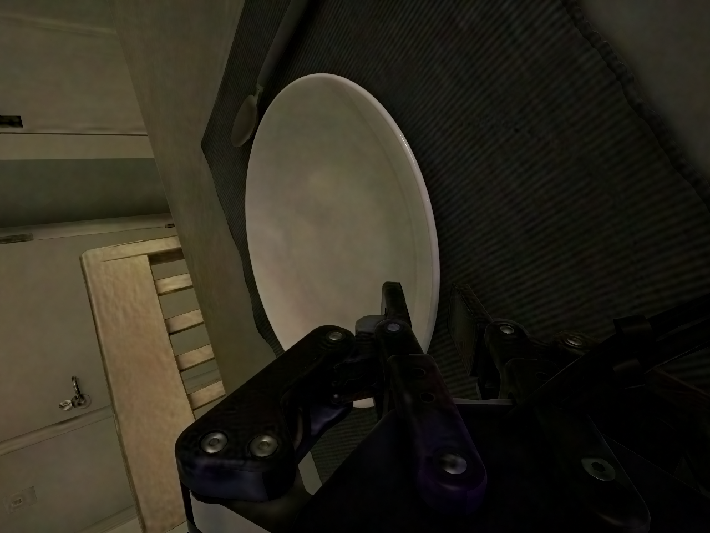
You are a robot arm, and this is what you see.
the chair seen at [142, 336] depth value	60 centimeters
real distance the spoon seen at [249, 112] to the chair seen at [142, 336]	43 centimeters
viewer distance to the spoon seen at [249, 112]	32 centimeters
